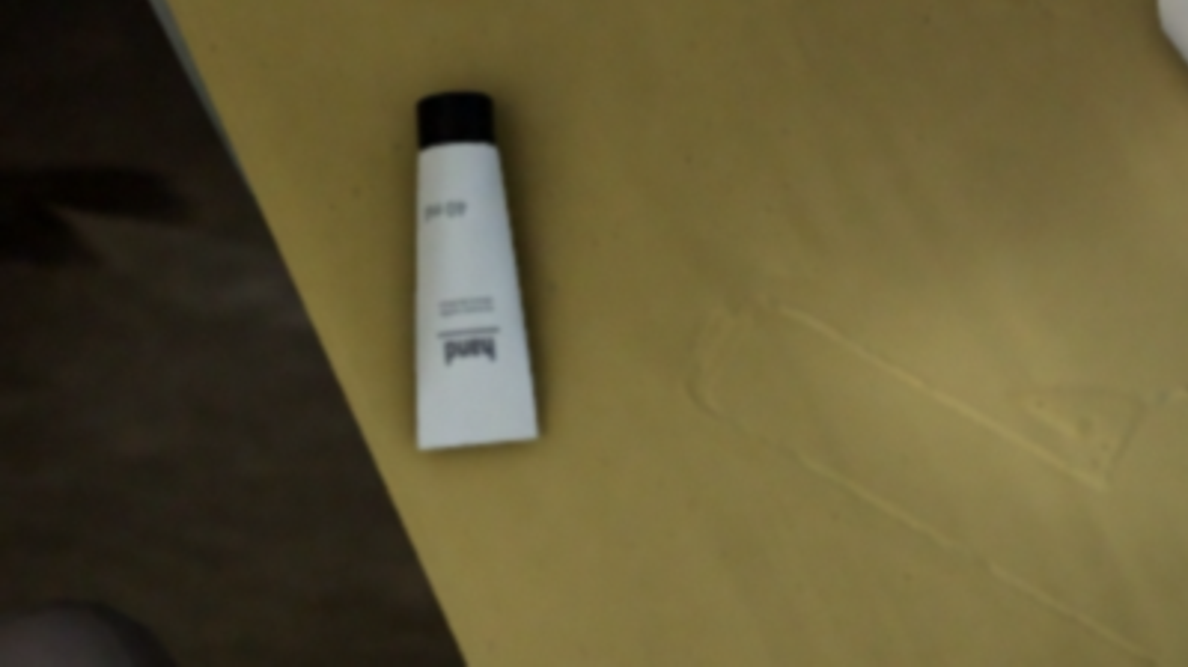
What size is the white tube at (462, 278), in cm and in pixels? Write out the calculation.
Physical span ≈ 11.6 cm
Opposite edges: (444, 92), (478, 443)
Span in pixels = √((478 − 444)² + (443 − 92)²) = 353 px
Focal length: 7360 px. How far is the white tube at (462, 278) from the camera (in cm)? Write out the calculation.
Distance from the camera = focal length × physical span / span in pixels = 7360 × 11.6 / 353 = 241.9 cm
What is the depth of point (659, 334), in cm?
241.5
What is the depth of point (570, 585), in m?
2.387
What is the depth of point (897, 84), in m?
2.441
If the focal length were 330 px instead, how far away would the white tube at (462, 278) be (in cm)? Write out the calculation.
Distance from the camera = focal length × physical span / span in pixels = 330 × 11.6 / 353 = 10.8 cm
